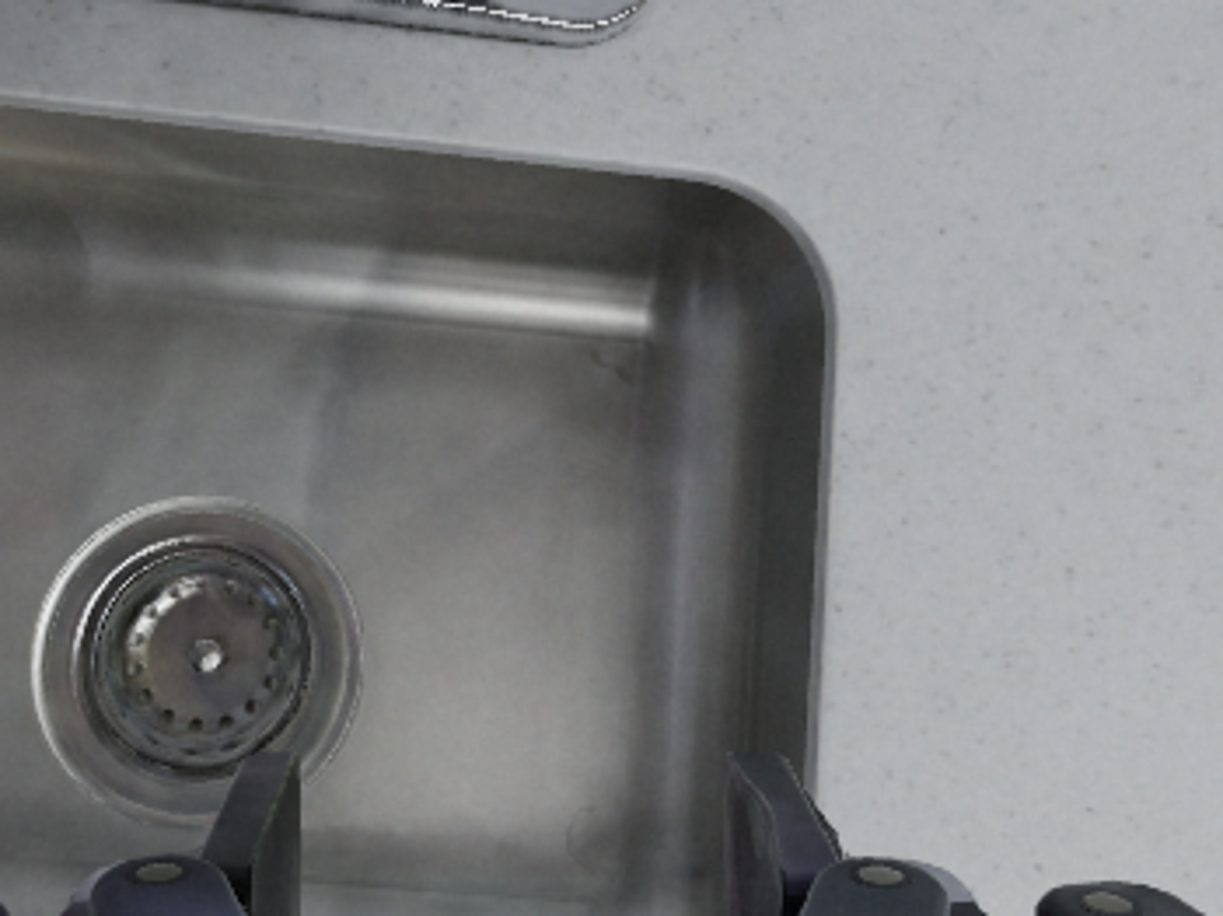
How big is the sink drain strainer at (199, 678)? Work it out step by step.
True span: about 8.1 cm
Opposite edges: (199, 546), (199, 769)
Span in pixels = 769 - 546 = 223 px
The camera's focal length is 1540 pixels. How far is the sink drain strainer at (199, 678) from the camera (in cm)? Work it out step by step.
Depth = focal length * true span / span in pixels = 1540 * 8.1 / 223 = 55.9 cm
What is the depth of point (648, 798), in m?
0.568
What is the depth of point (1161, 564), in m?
0.449
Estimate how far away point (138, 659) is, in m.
0.595
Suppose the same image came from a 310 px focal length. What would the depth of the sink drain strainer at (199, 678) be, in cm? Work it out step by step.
Depth = focal length * true span / span in pixels = 310 * 8.1 / 223 = 11.3 cm
